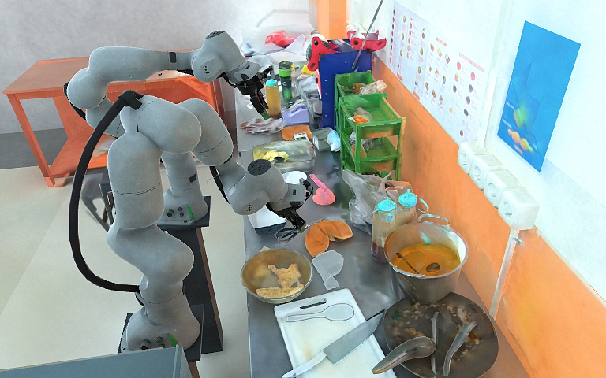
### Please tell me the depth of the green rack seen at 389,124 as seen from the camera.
It's about 1.60 metres away.

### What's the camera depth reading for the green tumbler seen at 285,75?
Estimated at 2.70 metres.

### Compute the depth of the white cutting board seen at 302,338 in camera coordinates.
Close to 1.27 metres.

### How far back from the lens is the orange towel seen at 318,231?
Its depth is about 1.62 metres.

